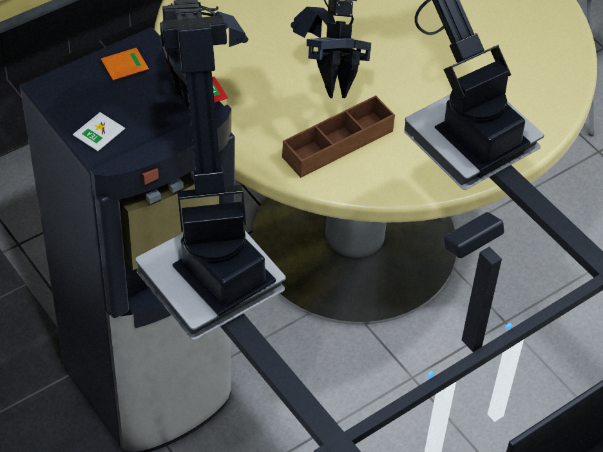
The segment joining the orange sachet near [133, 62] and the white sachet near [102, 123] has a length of 0.17 m.
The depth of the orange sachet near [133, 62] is 2.86 m.
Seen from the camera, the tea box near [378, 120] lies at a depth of 3.14 m.
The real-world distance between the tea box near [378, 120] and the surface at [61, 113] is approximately 0.72 m.
